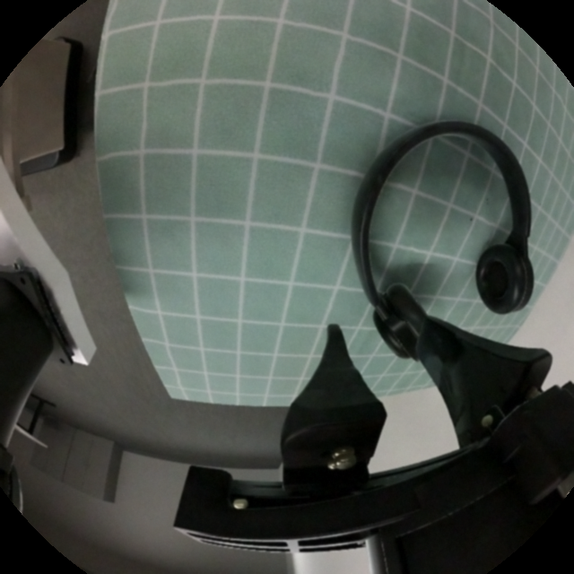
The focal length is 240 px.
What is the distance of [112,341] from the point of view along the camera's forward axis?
1.298m

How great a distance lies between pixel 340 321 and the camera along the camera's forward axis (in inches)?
9.01

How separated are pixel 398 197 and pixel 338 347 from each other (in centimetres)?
12.9

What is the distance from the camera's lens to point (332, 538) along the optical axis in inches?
1.30

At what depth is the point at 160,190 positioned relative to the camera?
0.141m

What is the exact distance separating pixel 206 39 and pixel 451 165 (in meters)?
0.192

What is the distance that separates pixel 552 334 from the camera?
22.0 centimetres

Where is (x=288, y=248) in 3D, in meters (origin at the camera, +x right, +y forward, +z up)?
(0.001, 0.177, 0.028)

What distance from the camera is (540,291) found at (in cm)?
24.7

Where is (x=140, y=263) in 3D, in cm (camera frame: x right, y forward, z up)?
(-12.1, 17.2, 2.0)

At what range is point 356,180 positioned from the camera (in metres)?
0.148

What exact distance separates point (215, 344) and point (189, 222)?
0.432 ft

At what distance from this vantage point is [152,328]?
0.217m

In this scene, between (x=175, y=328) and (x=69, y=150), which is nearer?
(x=175, y=328)

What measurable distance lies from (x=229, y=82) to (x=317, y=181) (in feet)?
0.286

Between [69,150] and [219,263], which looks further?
[69,150]

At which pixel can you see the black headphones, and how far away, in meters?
[510, 278], 0.145 meters
